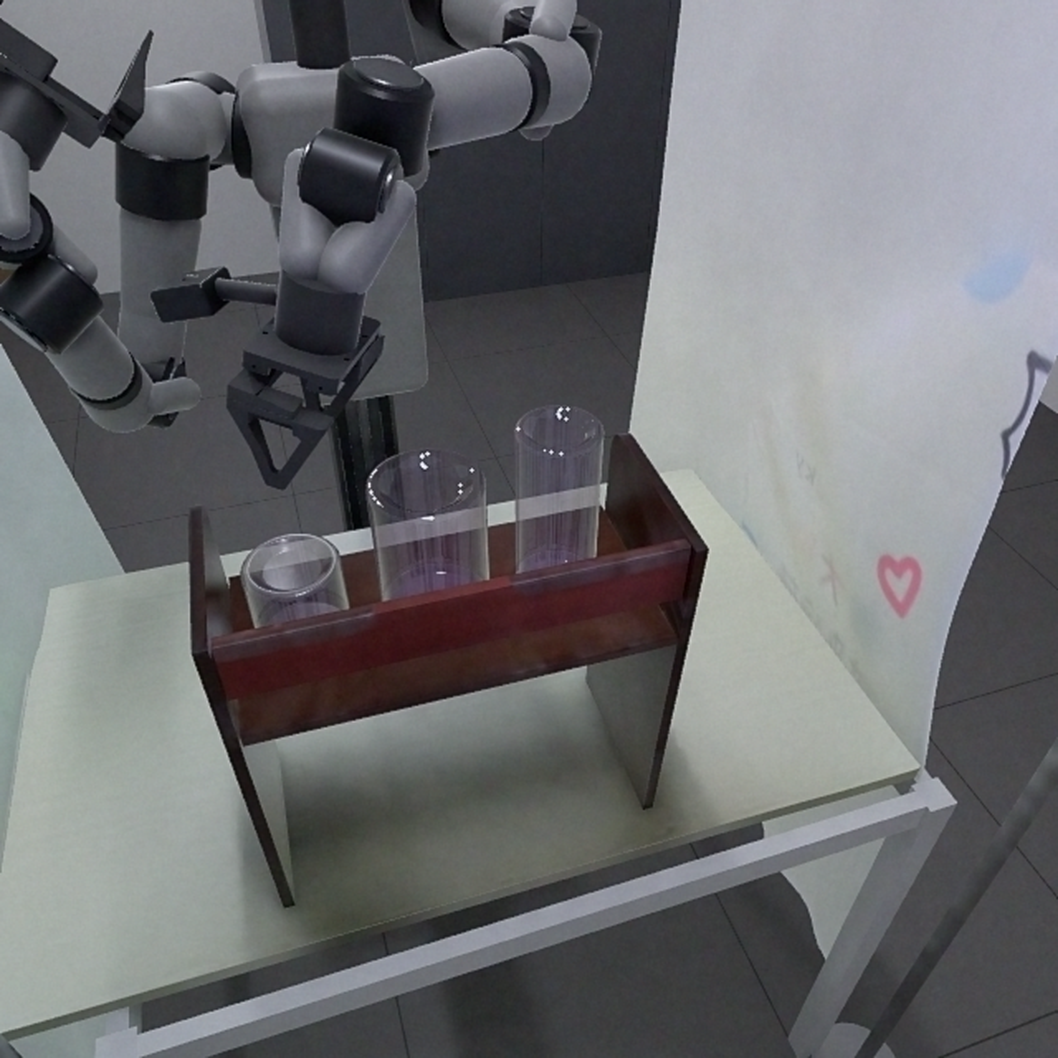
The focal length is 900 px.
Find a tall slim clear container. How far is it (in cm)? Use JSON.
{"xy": [561, 435], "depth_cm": 71.8}
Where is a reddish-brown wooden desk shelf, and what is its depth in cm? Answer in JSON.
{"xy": [643, 655], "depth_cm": 87.8}
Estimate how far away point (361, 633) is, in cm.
66.8
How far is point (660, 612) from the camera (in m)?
0.802
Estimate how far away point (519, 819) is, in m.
0.958
